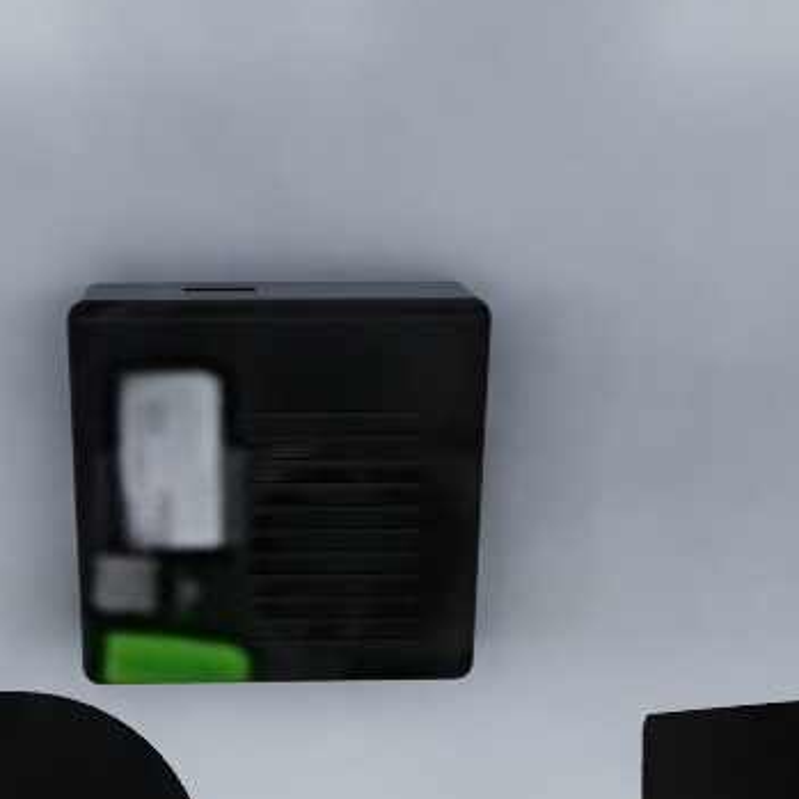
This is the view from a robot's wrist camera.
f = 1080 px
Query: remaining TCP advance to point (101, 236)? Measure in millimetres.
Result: ~86 mm.
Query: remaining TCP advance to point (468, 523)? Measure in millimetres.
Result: ~76 mm.
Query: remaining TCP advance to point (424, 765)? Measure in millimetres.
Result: ~113 mm.
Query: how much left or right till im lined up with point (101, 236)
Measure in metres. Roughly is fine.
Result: Left by 0.02 m.
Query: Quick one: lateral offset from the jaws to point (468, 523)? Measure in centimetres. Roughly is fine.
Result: Right by 4 cm.
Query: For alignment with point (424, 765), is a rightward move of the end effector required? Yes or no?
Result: Yes.
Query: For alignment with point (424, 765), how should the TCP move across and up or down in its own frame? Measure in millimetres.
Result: Right by 41 mm, down by 44 mm.
